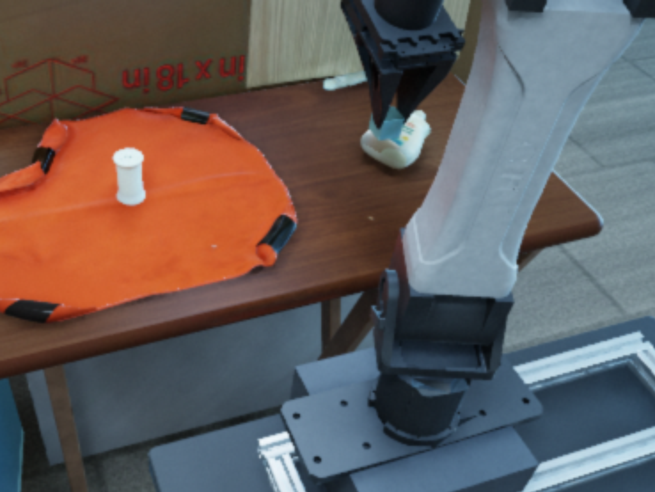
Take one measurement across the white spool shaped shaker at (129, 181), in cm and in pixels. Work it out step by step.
Actual size ≈ 5.4 cm
Edges: (128, 149), (130, 203)
Apparent size = √((130 - 128)² + (203 - 149)²) = 54 px
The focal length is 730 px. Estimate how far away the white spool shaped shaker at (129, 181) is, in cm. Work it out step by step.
Distance from the camera = focal length × actual size / apparent size = 730 × 5.4 / 54 = 73.0 cm
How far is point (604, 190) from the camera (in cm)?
203.1
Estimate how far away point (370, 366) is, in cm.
61.1
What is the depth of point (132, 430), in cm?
133.1
